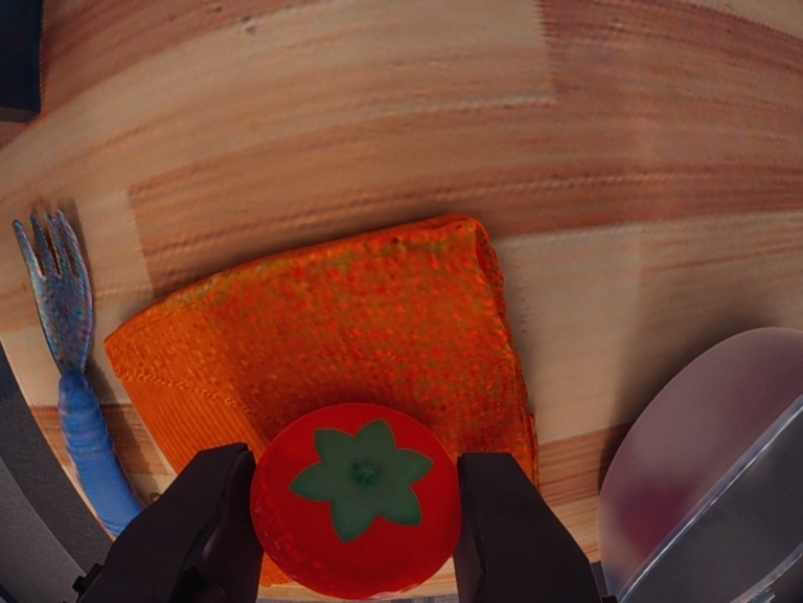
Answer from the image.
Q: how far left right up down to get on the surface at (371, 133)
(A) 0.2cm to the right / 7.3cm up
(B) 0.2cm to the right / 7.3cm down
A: A
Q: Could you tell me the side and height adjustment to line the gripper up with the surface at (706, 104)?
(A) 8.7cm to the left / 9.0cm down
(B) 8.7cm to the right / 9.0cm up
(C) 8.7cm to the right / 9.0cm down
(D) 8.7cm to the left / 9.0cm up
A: B
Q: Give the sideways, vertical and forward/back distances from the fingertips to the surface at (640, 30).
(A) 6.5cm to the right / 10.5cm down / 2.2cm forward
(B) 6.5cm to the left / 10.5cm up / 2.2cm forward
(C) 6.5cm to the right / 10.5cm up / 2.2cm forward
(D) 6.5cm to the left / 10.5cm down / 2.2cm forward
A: C
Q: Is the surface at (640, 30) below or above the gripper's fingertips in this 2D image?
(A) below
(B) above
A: B
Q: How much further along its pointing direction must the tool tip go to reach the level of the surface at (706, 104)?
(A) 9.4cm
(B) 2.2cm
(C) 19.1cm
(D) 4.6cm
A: B
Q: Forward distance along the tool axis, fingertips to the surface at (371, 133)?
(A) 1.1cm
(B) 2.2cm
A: B
